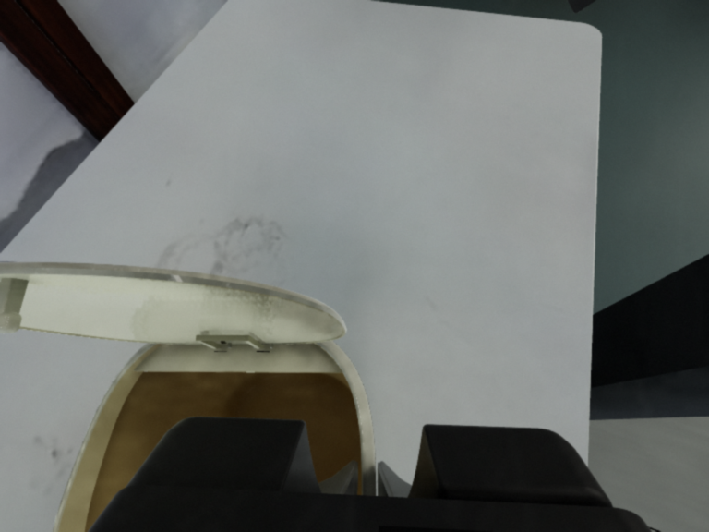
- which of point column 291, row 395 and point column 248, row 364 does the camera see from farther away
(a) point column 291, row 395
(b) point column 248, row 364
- (a) point column 291, row 395
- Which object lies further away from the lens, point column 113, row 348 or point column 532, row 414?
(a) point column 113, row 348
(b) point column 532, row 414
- (a) point column 113, row 348
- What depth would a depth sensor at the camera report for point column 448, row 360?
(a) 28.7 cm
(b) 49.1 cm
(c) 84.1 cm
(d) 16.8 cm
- (a) 28.7 cm
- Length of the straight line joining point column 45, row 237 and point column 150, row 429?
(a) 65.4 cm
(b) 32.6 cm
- (b) 32.6 cm
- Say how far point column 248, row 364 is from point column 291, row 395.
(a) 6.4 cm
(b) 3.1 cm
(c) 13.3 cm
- (c) 13.3 cm
